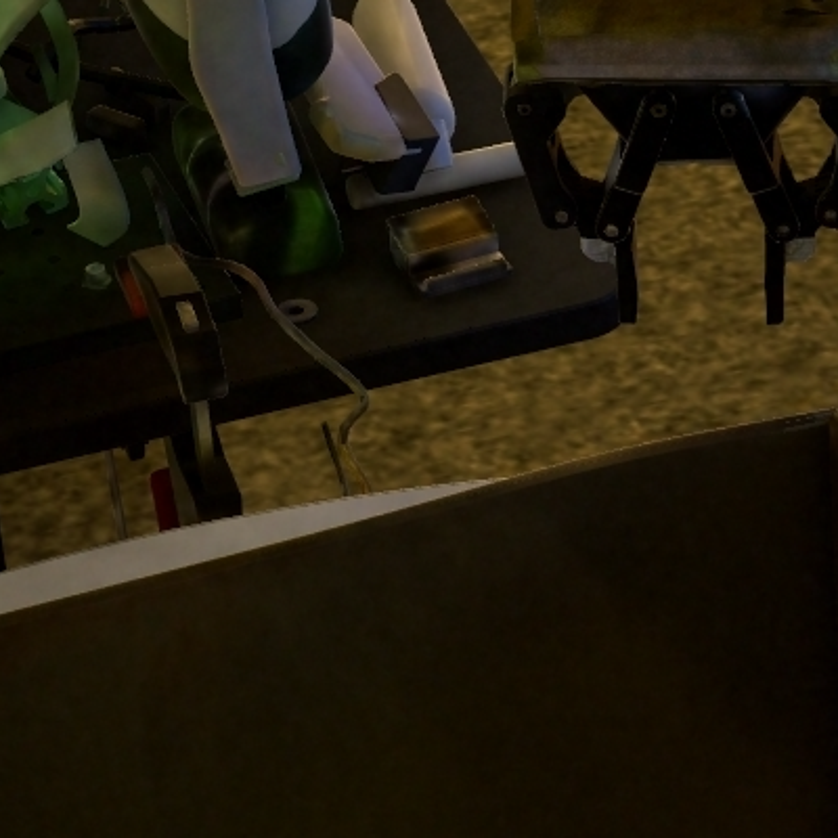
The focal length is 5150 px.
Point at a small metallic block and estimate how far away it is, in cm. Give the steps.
Pixel: (461, 227)
Endpoints: (395, 261), (496, 234)
Size in the image = √((496 - 395)² + (261 - 234)²) = 105 px
Actual size ≈ 4.6 cm
Distance = focal length · actual size / size in the image = 5150 · 4.6 / 105 = 225.6 cm
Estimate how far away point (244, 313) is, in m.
2.253
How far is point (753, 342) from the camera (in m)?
3.566
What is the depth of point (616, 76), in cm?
175.0
